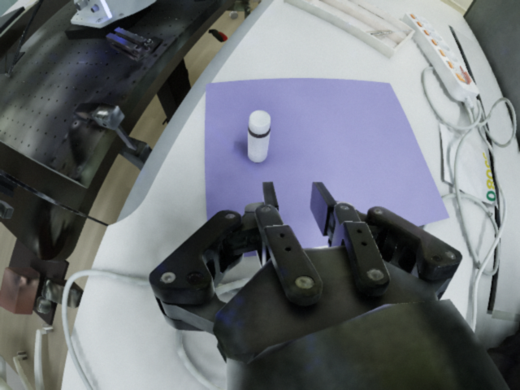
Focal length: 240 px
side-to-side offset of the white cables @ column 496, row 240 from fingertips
13.4 in to the right, more or less.
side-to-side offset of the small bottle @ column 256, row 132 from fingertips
0.9 in to the left, more or less.
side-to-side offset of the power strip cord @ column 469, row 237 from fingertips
11.7 in to the right, more or less.
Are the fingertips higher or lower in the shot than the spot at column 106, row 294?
The fingertips are higher in the shot.
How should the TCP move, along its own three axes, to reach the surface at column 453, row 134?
The gripper should go 13.5 in to the right, 1.1 in up and 7.2 in forward.
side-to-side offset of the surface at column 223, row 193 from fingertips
2.4 in to the left, more or less.
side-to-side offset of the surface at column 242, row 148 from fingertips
1.5 in to the left, more or less.
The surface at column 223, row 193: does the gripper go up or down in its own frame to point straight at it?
In the end effector's frame, pointing straight at the surface at column 223, row 193 requires the gripper to move down.
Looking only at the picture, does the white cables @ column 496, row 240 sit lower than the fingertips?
Yes.
